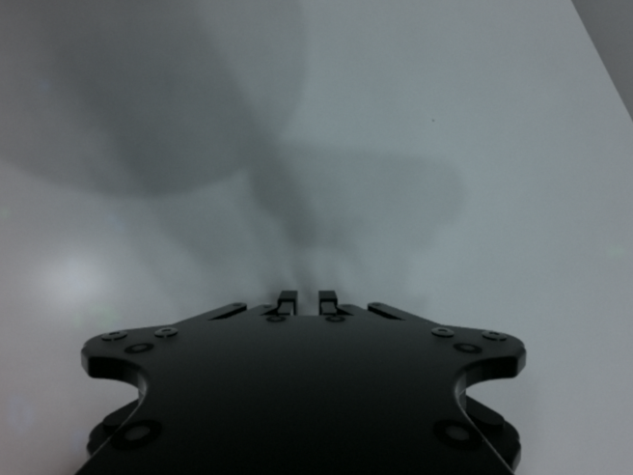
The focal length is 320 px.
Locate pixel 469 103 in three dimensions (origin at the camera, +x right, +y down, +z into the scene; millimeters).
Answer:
(91, -79, 193)

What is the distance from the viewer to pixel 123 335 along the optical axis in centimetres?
6.5

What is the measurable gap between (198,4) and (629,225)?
0.297 m

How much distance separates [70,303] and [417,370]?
0.137m

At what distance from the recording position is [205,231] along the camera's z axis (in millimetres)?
142

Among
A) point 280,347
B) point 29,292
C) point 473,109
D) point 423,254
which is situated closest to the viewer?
point 280,347

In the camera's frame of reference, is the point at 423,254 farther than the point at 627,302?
No

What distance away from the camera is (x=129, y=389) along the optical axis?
0.127 m

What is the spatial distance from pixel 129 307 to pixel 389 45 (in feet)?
0.615

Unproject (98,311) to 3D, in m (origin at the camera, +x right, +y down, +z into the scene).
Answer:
(-0.089, 0.030, 0.127)

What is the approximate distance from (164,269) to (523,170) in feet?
0.692

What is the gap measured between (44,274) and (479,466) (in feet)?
0.510

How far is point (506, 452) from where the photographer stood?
0.059m

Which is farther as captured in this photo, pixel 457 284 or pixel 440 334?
pixel 457 284

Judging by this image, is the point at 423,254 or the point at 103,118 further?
the point at 423,254

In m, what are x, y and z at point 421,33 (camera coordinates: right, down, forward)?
(0.060, -0.117, 0.189)

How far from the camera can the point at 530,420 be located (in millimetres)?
180

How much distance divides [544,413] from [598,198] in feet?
0.471

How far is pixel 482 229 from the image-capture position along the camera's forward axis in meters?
0.185

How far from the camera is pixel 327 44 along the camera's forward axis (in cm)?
17.1

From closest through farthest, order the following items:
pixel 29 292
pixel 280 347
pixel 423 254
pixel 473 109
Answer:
pixel 280 347
pixel 29 292
pixel 423 254
pixel 473 109

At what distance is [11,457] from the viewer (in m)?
0.114

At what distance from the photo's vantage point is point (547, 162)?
205mm
